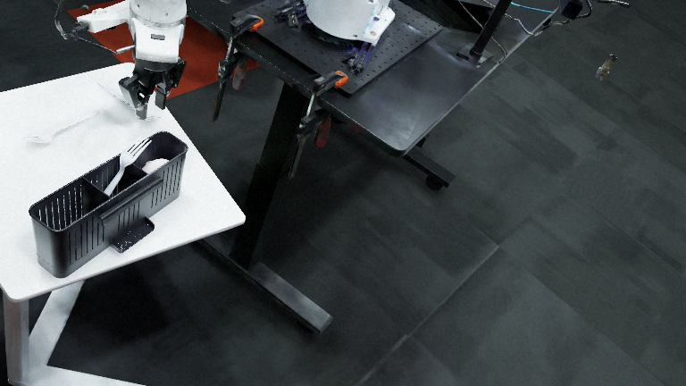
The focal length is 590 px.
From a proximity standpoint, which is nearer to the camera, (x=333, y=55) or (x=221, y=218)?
(x=221, y=218)

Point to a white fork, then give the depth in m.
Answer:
[49,138], 1.027 m

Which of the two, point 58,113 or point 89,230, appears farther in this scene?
point 58,113

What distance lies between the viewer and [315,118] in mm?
1157

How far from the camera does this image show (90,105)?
1.114m

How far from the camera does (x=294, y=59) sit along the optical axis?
117.6 centimetres

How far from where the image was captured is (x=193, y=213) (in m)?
1.020

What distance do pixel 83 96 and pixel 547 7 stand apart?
1.338 meters

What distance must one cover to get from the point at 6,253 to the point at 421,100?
799 mm

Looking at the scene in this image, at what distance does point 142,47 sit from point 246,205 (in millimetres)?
674

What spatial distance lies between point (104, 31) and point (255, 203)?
4.236 ft

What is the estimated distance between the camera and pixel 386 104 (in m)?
1.183

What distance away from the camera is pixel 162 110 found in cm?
116.6

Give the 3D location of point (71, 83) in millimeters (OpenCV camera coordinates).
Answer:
(-520, -210, 1138)

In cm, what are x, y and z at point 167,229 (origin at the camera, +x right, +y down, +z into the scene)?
(-29.1, 6.0, 98.1)

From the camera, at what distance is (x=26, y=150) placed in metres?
0.999

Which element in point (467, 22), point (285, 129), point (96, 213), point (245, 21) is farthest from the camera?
point (467, 22)

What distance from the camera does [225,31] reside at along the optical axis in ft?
3.881
